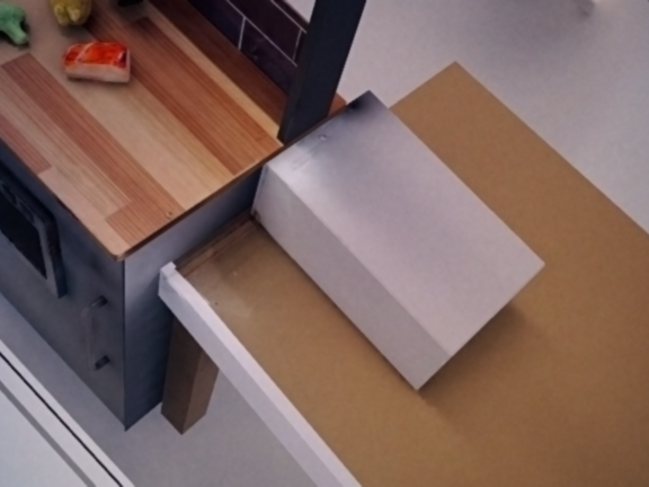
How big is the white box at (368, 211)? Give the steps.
True span ≈ 26.5 cm
Endpoints: (299, 140), (481, 327)
Apparent span = sqrt((481 - 299)^2 + (327 - 140)^2) = 261 px
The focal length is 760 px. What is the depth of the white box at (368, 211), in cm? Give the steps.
Depth = focal length * true span / apparent span = 760 * 26.5 / 261 = 77.2 cm
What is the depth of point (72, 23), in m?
0.73
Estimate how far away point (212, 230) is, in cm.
80.8
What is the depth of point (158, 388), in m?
1.13
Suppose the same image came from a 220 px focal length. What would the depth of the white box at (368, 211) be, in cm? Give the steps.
Depth = focal length * true span / apparent span = 220 * 26.5 / 261 = 22.3 cm
